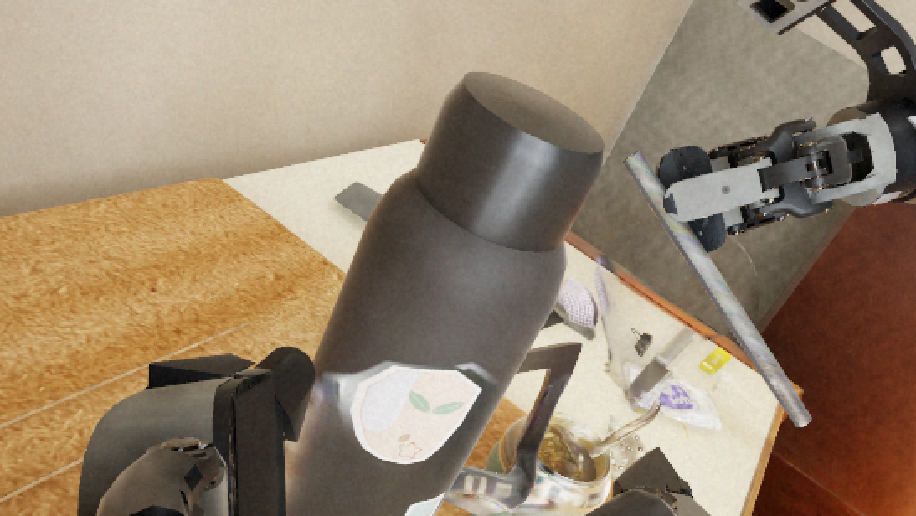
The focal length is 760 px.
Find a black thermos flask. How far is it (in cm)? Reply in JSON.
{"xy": [473, 307], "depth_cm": 31.8}
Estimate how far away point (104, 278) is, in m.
0.557
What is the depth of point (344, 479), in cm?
37.1
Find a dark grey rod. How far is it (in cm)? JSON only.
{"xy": [648, 185], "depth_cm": 39.5}
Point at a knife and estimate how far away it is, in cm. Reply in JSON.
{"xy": [653, 377], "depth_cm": 79.6}
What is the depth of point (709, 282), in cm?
40.5
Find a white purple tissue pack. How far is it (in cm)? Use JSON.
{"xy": [690, 409], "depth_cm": 77.3}
